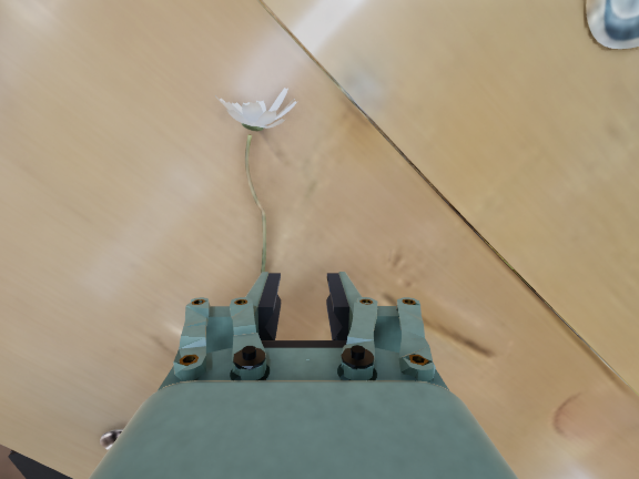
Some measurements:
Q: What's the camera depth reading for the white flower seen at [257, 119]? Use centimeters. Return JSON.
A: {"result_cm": 18}
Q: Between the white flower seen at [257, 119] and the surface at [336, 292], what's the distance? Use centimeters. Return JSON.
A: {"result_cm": 11}
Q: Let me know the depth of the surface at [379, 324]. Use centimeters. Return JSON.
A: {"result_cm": 14}
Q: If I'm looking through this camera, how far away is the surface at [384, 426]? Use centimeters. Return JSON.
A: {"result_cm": 7}
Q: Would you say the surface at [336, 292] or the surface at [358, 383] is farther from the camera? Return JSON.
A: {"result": "surface at [336, 292]"}
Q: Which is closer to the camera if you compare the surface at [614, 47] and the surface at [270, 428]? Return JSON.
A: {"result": "surface at [270, 428]"}
